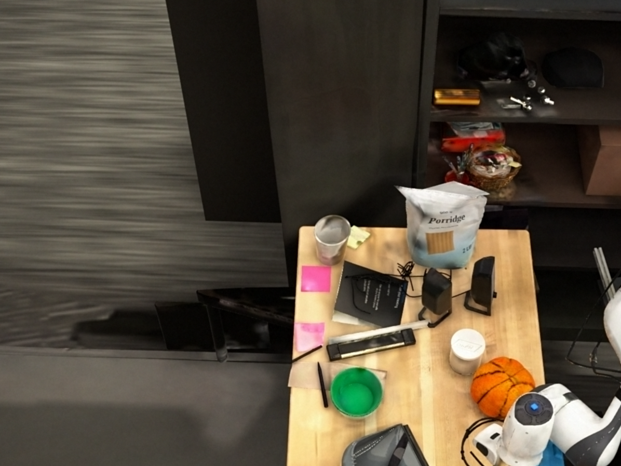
The range from the camera to the long black bar seen at [404, 338] is 8.0 feet.
Relative to the camera, the printed card seen at [384, 303] sits at a depth of 8.2 feet.
A straight line from the pink note seen at [312, 278] to the green bowl seen at [365, 392] would be 1.1 feet long.
